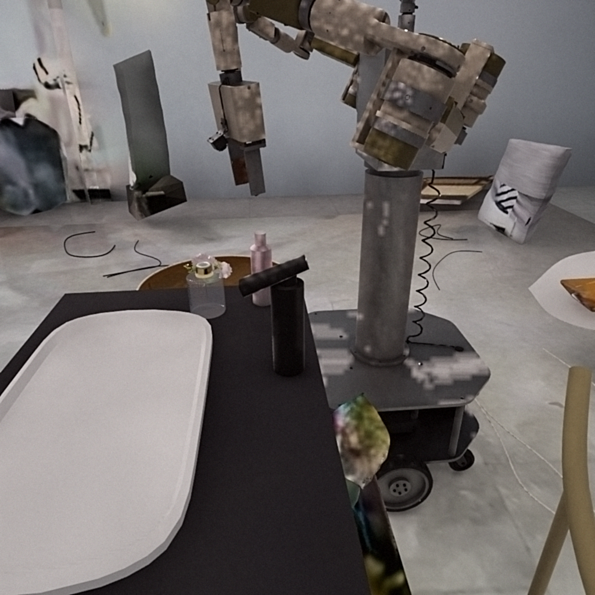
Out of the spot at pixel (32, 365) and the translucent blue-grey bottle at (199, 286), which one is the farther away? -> The translucent blue-grey bottle at (199, 286)
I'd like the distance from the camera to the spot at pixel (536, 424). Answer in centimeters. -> 173.7 cm
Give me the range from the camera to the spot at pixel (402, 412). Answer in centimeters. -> 150.6 cm
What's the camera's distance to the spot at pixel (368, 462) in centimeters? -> 79.3 cm
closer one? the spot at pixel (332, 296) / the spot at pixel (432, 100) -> The spot at pixel (432, 100)
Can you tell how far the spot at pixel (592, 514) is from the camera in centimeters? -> 54.9 cm
